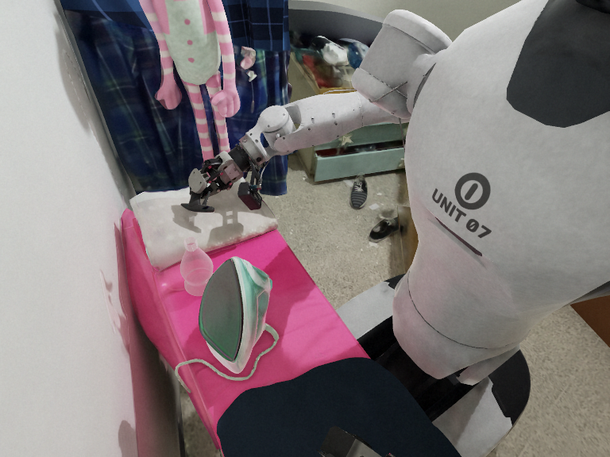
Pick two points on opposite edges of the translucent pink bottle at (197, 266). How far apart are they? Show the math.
Physical size ≈ 6.3 cm
Edges: (180, 266), (212, 266)
Size in the image = 212 - 180 = 32 px
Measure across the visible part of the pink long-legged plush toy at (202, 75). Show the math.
Physical size ≈ 18.7 cm
Edges: (161, 82), (235, 70)
Size in the image = √((235 - 161)² + (82 - 70)²) = 75 px
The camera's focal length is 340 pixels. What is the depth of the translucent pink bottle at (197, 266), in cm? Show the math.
Depth = focal length · physical size / size in the image = 340 · 6.3 / 32 = 66.9 cm
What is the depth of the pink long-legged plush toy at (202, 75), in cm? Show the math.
Depth = focal length · physical size / size in the image = 340 · 18.7 / 75 = 84.8 cm
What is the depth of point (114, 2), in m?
0.762
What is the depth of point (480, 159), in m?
0.322
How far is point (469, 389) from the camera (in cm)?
105.5
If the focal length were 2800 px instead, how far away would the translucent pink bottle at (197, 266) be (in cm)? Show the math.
Depth = focal length · physical size / size in the image = 2800 · 6.3 / 32 = 551.2 cm
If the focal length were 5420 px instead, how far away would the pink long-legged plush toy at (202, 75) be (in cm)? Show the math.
Depth = focal length · physical size / size in the image = 5420 · 18.7 / 75 = 1351.4 cm
